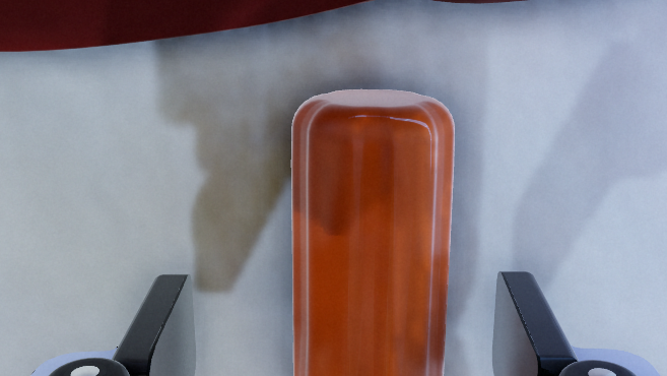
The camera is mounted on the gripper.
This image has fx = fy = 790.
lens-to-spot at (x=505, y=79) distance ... 155 millimeters
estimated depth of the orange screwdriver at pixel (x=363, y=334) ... 139 millimeters
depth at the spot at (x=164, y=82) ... 156 millimeters
